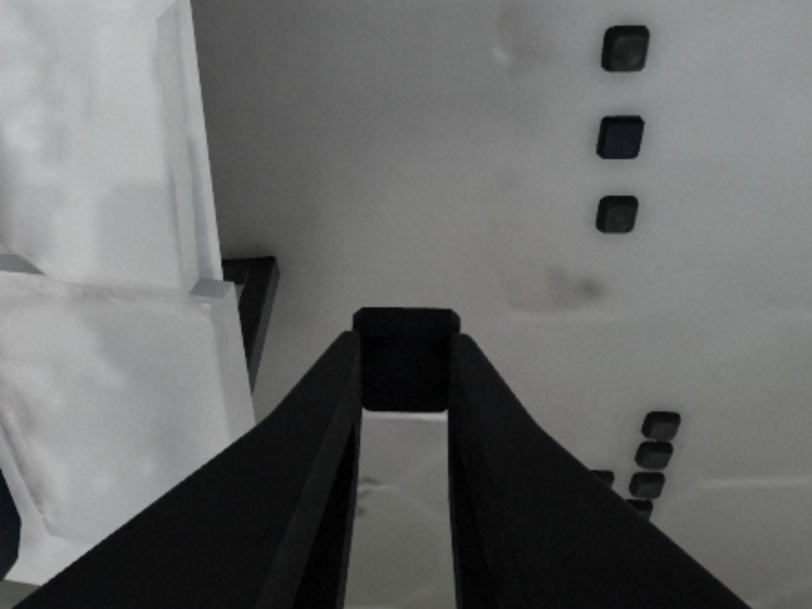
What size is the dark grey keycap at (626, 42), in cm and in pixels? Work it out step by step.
Actual span ~ 1.8 cm
Opposite edges: (626, 25), (626, 72)
Span in the image = 72 - 25 = 47 px
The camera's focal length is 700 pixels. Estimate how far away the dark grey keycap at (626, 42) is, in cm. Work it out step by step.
Distance from the camera = focal length * actual span / span in the image = 700 * 1.8 / 47 = 26.8 cm
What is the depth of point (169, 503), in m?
0.062
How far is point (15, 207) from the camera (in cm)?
14.5
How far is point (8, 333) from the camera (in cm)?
16.5
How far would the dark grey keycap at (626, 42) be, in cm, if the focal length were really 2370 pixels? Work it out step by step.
Distance from the camera = focal length * actual span / span in the image = 2370 * 1.8 / 47 = 90.8 cm
